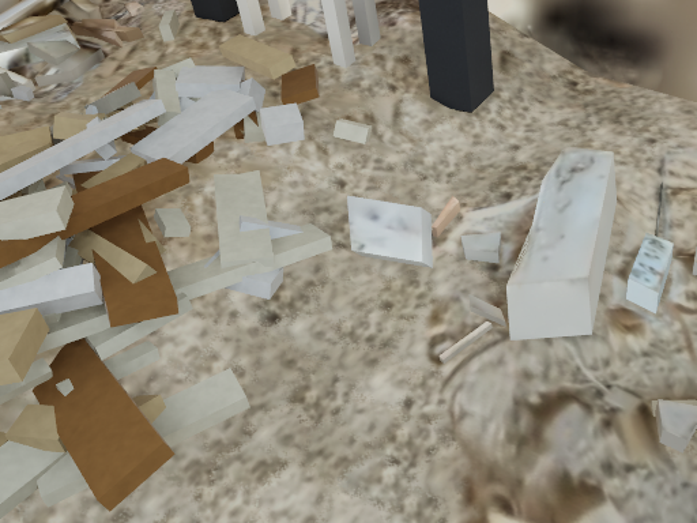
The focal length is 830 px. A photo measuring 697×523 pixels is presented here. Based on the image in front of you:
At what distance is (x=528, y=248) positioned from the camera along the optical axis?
5.103 feet

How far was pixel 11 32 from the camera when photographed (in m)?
2.276

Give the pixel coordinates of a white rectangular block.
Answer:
(390, 243)

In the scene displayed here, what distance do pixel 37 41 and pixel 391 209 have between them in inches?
46.79

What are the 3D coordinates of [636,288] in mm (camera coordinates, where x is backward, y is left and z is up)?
(-1539, -536, -49)

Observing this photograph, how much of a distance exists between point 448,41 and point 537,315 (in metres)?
0.737

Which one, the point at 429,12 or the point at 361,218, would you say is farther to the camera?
the point at 429,12

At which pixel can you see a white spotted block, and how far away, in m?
(651, 281), 1.542 m

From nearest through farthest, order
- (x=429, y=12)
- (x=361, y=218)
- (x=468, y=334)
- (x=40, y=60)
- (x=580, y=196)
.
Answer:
(x=468, y=334) < (x=580, y=196) < (x=361, y=218) < (x=429, y=12) < (x=40, y=60)

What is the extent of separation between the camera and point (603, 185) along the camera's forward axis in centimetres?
163.2

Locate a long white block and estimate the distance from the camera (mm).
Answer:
(560, 281), 1491 mm

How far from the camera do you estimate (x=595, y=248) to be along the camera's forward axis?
5.044 feet

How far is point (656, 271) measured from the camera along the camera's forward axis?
61.48 inches

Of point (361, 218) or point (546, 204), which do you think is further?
point (361, 218)

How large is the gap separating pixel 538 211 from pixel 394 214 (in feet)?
0.971

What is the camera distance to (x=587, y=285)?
1.485 m

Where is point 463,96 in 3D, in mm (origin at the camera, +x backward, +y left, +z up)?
(-1972, -274, 395)

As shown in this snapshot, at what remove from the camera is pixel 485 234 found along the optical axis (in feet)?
5.515

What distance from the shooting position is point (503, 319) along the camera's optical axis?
60.01 inches

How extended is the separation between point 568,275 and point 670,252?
0.254 meters
